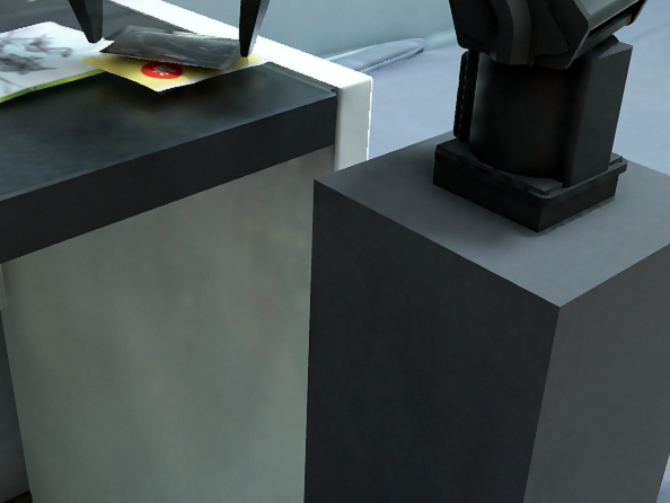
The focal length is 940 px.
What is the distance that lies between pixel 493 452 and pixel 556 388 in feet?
0.153

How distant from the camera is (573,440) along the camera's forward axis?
0.414 m

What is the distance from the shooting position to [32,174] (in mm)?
430

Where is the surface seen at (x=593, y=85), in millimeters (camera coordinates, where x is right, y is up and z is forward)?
(105, 68, 382)

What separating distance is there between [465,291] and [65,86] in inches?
10.79

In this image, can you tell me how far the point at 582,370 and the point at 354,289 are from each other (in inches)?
4.41

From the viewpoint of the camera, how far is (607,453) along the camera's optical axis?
449 mm

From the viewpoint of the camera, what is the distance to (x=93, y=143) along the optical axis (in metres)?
0.462

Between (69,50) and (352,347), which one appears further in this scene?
(69,50)

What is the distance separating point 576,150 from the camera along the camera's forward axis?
1.292ft

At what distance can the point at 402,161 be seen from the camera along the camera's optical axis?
1.516 feet

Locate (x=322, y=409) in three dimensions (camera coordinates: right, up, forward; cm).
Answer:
(-0.7, -8.4, 49.9)

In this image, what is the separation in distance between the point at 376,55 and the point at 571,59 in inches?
36.81

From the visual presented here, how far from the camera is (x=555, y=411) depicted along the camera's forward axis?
38.8 centimetres

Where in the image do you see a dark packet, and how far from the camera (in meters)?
[125,38], 0.539 meters

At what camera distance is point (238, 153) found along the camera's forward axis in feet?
1.642

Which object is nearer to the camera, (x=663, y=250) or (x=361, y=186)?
(x=663, y=250)

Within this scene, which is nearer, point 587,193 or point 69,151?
point 587,193
